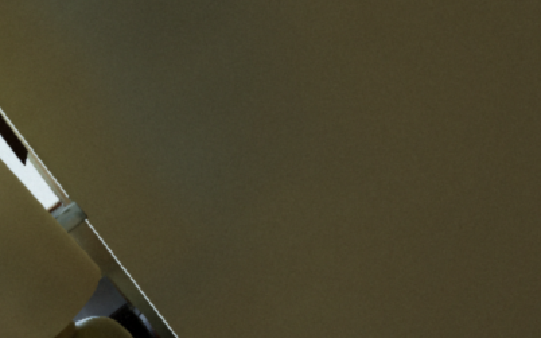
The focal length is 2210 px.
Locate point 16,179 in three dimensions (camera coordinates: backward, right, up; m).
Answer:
(-3.661, -0.421, -0.018)

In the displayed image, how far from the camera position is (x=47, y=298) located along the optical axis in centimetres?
360.4

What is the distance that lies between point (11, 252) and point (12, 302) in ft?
0.266

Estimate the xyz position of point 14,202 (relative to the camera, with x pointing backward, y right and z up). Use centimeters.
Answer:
(-360.9, -42.0, -5.5)

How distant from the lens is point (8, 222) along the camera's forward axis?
3.586m

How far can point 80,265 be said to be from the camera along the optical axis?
12.042 feet

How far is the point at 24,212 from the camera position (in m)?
3.620

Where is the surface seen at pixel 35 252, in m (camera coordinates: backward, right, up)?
(-3.606, -0.384, -0.136)

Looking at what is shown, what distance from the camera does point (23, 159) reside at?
375.7 cm

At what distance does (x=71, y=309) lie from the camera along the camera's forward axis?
362.5cm

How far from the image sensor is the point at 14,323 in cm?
359.0

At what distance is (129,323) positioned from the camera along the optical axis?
4481 mm

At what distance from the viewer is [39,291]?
3.598m

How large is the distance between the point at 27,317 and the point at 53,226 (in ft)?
0.548
